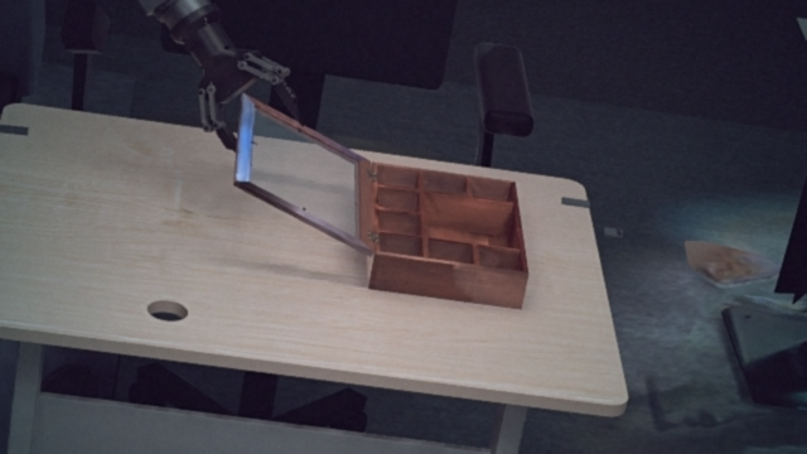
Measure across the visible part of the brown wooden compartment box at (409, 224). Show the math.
Actual size ~ 38.9 cm
Edges: (234, 167), (527, 263)
Apparent size = sqrt((527 - 234)**2 + (263 - 167)**2) = 308 px
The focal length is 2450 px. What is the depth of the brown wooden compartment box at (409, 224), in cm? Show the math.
Depth = focal length * actual size / apparent size = 2450 * 38.9 / 308 = 309.4 cm
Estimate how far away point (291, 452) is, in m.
3.18
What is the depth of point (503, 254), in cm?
306.6
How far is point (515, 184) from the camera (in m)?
3.23
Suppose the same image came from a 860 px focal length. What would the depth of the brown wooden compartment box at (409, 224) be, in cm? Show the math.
Depth = focal length * actual size / apparent size = 860 * 38.9 / 308 = 108.6 cm
